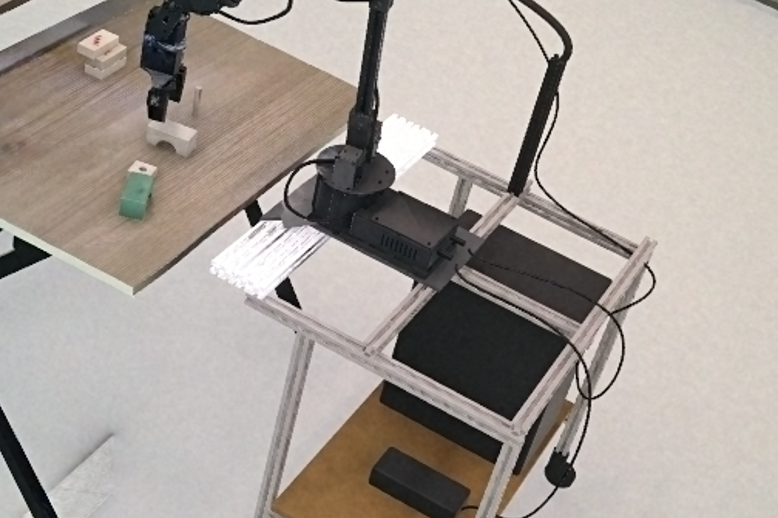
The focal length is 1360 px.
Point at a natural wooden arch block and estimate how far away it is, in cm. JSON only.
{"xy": [176, 134], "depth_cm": 185.7}
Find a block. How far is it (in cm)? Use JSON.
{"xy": [101, 40], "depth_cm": 196.4}
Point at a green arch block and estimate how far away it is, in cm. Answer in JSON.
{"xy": [130, 204], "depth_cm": 172.5}
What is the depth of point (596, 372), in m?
2.159
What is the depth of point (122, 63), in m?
2.004
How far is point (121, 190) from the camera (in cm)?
178.0
